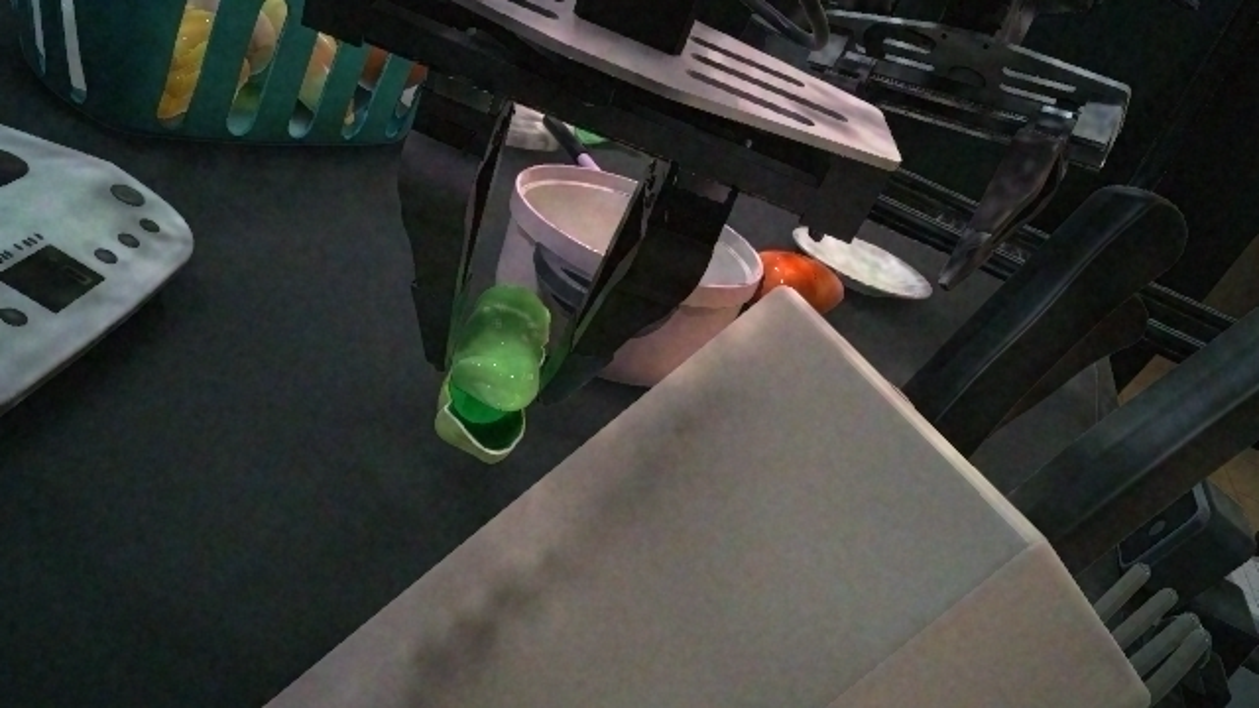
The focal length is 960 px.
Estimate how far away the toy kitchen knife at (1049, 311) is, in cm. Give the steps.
Actual size ≈ 1.5 cm
Edges: (1013, 275), (1079, 342)
Size in the image = √((1079 − 1013)² + (342 − 275)²) = 94 px
Depth = focal length × actual size ÷ size in the image = 960 × 1.5 ÷ 94 = 15.3 cm
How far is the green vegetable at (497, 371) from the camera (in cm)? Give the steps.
Actual size ≈ 2.6 cm
Edges: (452, 356), (538, 386)
Size in the image = √((538 − 452)² + (386 − 356)²) = 91 px
Depth = focal length × actual size ÷ size in the image = 960 × 2.6 ÷ 91 = 27.4 cm
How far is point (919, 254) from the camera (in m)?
0.78
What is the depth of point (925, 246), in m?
0.81
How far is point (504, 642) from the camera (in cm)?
16.0
